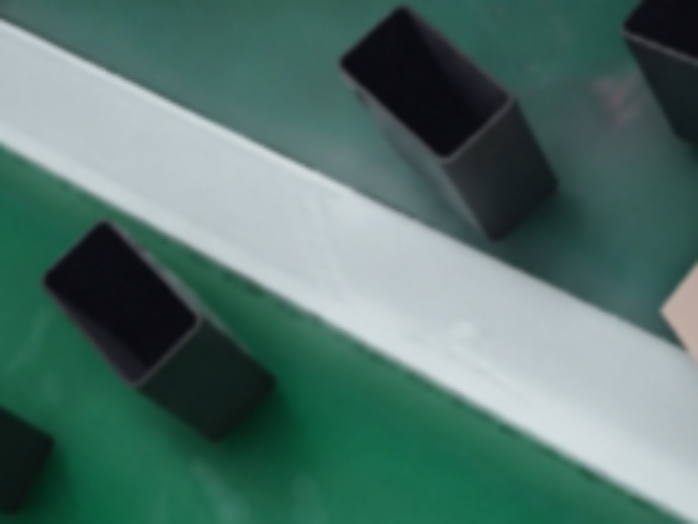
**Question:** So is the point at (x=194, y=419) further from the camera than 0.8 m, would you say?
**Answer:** No

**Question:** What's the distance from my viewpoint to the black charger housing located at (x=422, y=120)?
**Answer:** 0.452 m

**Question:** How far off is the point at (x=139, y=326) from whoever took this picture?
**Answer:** 0.464 m

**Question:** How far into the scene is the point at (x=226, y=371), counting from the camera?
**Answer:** 0.415 m

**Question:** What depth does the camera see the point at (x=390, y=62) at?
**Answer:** 0.426 m

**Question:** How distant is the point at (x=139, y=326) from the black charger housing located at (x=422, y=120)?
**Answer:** 0.114 m

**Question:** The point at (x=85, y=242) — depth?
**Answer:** 0.427 m

